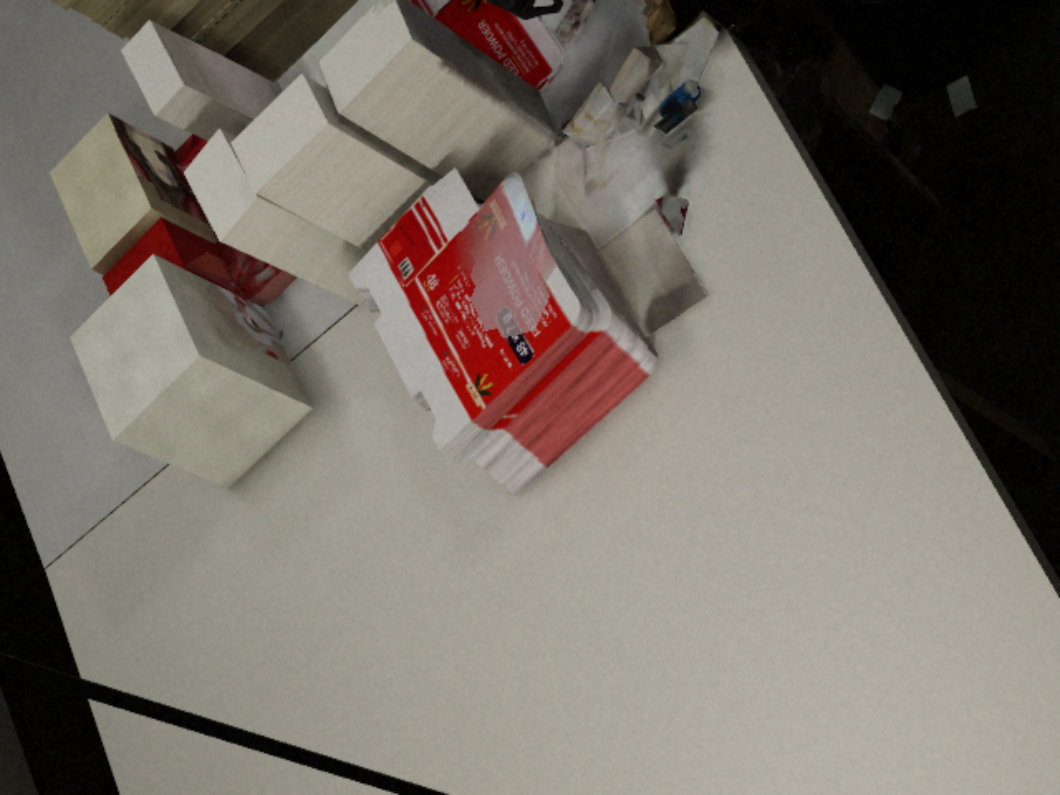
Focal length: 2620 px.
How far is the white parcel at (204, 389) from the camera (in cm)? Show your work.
Real size ~ 30.2 cm
Endpoints: (110, 296), (266, 451)
Size in the image = sqrt((266 - 110)**2 + (451 - 296)**2) = 220 px
Distance = focal length * real size / size in the image = 2620 * 30.2 / 220 = 359.7 cm
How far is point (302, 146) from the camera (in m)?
3.287
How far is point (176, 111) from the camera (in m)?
3.524
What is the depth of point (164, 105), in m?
3.506
